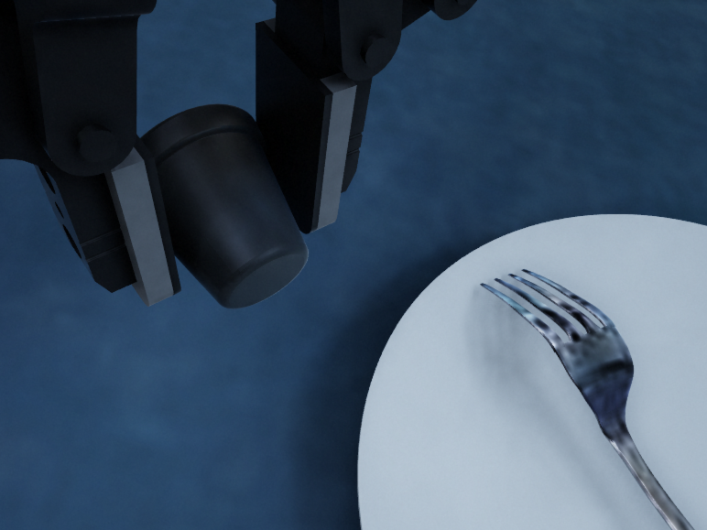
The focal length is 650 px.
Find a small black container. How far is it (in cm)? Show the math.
Location: (228, 205)
Edge pixels: (184, 110), (260, 301)
Size in pixels = sqrt((260 - 184)^2 + (301 - 110)^2) = 206 px
Real size ≈ 3.8 cm
Depth = focal length * real size / size in pixels = 650 * 3.8 / 206 = 12.0 cm
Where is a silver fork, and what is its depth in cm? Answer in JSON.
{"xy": [602, 353], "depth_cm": 18.2}
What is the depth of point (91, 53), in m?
0.08
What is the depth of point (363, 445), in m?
0.17
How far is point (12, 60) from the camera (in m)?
0.08
